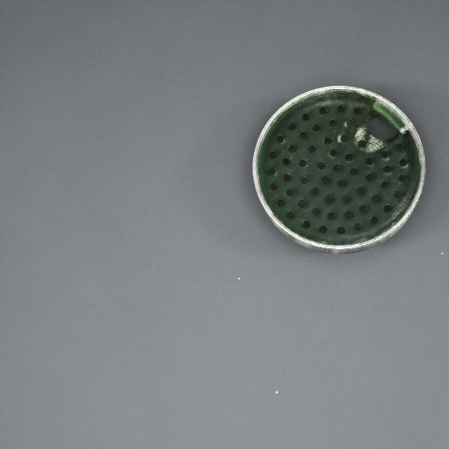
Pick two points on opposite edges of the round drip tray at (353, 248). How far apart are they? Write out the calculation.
Actual size: about 9.2 cm
Opposite edges: (302, 94), (377, 244)
Size in pixels = sqrt((377 - 302)^2 + (244 - 94)^2) = 168 px
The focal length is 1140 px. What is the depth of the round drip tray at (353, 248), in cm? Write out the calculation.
Distance from the camera = focal length * actual size / size in pixels = 1140 * 9.2 / 168 = 62.4 cm
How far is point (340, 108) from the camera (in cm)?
62.2
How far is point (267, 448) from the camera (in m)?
0.601
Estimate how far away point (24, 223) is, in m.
0.645
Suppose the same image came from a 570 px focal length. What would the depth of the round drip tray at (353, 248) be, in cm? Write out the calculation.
Distance from the camera = focal length * actual size / size in pixels = 570 * 9.2 / 168 = 31.2 cm
